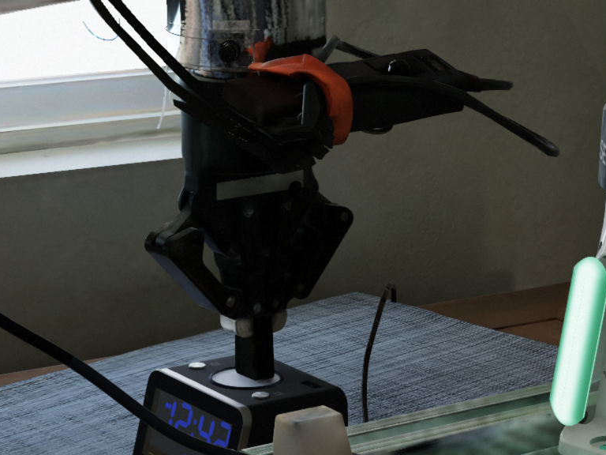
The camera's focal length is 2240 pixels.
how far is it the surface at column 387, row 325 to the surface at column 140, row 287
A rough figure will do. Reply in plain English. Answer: The distance separating the surface at column 387, row 325 and the surface at column 140, row 287 is roughly 0.2 metres.
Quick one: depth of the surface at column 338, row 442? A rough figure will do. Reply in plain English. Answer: The photo places the surface at column 338, row 442 at a depth of 0.8 metres.
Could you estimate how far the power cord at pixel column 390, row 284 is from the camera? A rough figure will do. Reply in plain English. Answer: In this image, the depth of the power cord at pixel column 390, row 284 is roughly 1.6 metres.
